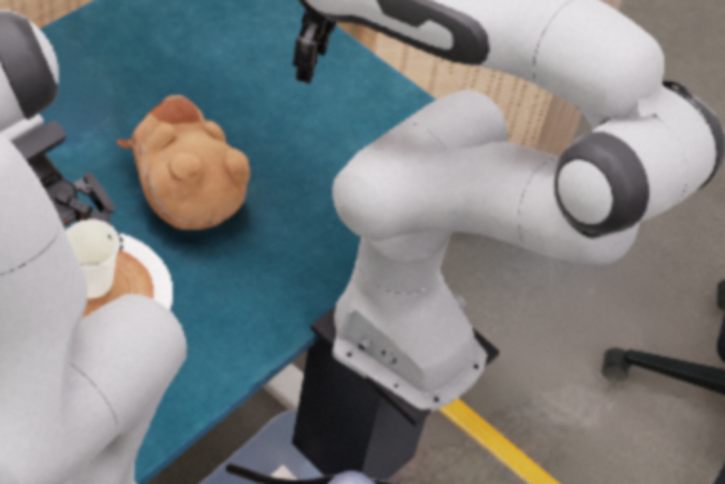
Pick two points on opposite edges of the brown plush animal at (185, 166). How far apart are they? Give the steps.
Physical size ≈ 14.9 cm
Edges: (148, 202), (223, 132)
Apparent size = sqrt((223 - 148)^2 + (202 - 132)^2) = 103 px
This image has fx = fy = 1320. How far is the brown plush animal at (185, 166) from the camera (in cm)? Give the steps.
Depth = focal length * physical size / apparent size = 1320 * 14.9 / 103 = 191.0 cm
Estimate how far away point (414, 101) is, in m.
2.151
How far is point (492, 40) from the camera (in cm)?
137.4
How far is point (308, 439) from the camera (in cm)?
202.7
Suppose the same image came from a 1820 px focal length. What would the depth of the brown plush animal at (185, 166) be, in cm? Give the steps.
Depth = focal length * physical size / apparent size = 1820 * 14.9 / 103 = 263.3 cm
